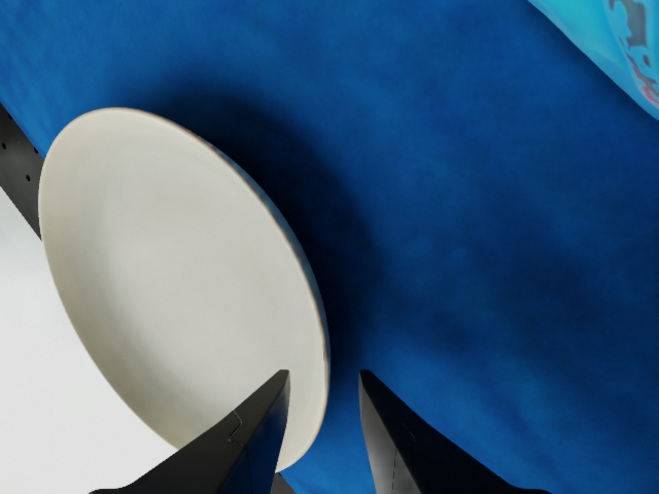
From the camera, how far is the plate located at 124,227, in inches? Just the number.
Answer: 8.8
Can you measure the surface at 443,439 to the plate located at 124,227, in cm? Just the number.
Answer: 21.0
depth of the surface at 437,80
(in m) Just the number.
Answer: 0.120
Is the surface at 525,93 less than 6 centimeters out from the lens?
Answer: No
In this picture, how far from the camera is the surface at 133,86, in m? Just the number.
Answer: 0.184
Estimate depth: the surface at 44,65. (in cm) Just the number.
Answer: 21.1
